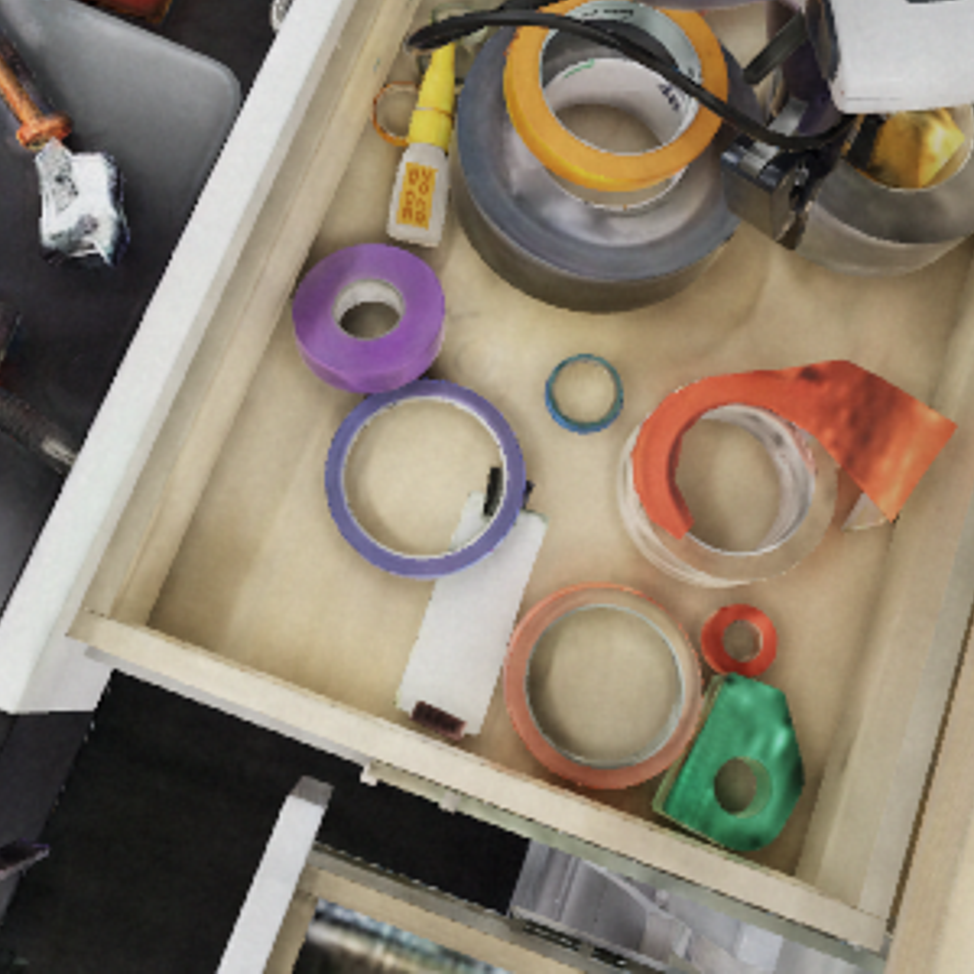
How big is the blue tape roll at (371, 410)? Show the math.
True size ≈ 9.3 cm
Opposite edges: (324, 478), (525, 478)
Size in pixels = 525 − 324 = 201 px
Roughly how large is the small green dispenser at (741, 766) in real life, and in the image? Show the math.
True size ≈ 7.2 cm
Opposite edges: (707, 837), (779, 689)
Size in pixels = √((779 − 707)² + (837 − 689)²) = 165 px
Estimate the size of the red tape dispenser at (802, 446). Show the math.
True size ≈ 14.2 cm
Opposite edges: (627, 529), (909, 396)
Size in pixels = √((909 − 627)² + (529 − 396)²) = 312 px
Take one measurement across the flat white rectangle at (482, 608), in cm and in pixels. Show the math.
True size ≈ 4.1 cm
Opposite edges: (432, 591), (515, 619)
Size in pixels = √((515 − 432)² + (619 − 591)²) = 88 px
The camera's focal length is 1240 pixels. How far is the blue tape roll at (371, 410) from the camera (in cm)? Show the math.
Distance from the camera = focal length × true size ÷ size in pixels = 1240 × 9.3 ÷ 201 = 57.4 cm
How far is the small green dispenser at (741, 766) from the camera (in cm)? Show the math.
Distance from the camera = focal length × true size ÷ size in pixels = 1240 × 7.2 ÷ 165 = 54.1 cm
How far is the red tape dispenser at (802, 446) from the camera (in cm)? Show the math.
Distance from the camera = focal length × true size ÷ size in pixels = 1240 × 14.2 ÷ 312 = 56.4 cm
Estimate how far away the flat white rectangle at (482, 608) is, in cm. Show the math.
Distance from the camera = focal length × true size ÷ size in pixels = 1240 × 4.1 ÷ 88 = 57.8 cm
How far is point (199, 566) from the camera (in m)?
0.578
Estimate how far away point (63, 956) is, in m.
1.186
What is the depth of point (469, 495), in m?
0.595
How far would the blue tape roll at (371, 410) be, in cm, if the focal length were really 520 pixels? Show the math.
Distance from the camera = focal length × true size ÷ size in pixels = 520 × 9.3 ÷ 201 = 24.1 cm
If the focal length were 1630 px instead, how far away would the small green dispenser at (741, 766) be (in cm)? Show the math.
Distance from the camera = focal length × true size ÷ size in pixels = 1630 × 7.2 ÷ 165 = 71.1 cm
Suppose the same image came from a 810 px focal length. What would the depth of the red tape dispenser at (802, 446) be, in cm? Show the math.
Distance from the camera = focal length × true size ÷ size in pixels = 810 × 14.2 ÷ 312 = 36.9 cm
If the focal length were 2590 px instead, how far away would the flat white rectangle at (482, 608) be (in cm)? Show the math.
Distance from the camera = focal length × true size ÷ size in pixels = 2590 × 4.1 ÷ 88 = 120.7 cm
